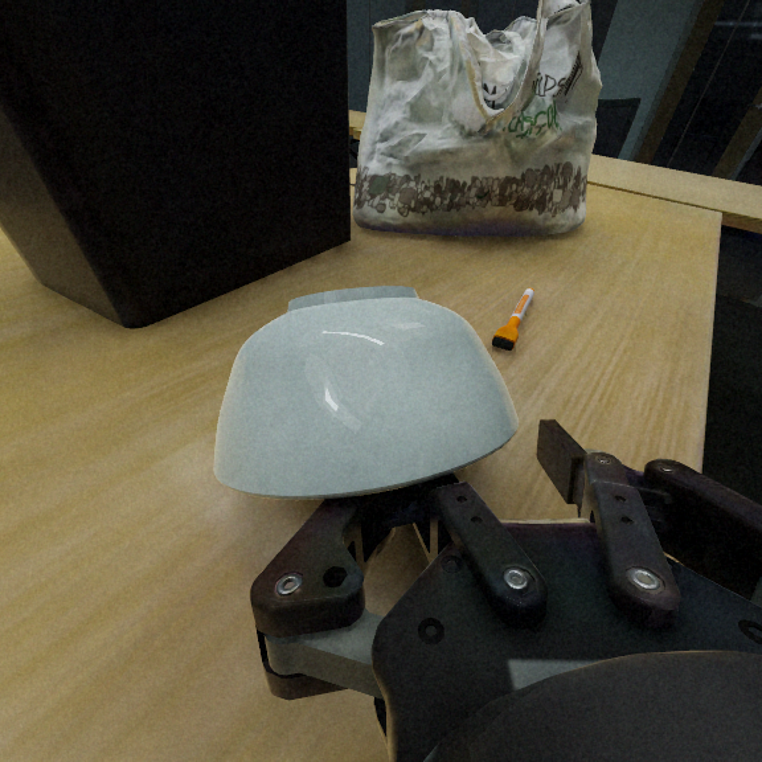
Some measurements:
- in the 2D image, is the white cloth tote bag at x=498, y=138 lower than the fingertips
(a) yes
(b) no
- b
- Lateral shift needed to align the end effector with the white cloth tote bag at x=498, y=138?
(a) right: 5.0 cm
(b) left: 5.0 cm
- a
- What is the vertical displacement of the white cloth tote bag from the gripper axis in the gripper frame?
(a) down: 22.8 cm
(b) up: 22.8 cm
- b
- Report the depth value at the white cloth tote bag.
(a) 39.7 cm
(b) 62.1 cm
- a
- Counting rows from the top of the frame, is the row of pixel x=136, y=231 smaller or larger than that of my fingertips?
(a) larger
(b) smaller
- b
